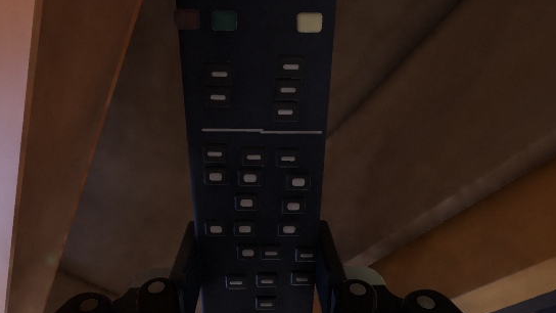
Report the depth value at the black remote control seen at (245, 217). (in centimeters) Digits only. 13.1
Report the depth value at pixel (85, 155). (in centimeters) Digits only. 8.6
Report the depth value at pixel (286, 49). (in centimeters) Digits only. 11.0
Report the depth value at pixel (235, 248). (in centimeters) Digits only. 13.5
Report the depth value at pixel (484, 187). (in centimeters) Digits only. 14.5
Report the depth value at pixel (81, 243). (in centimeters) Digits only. 50.2
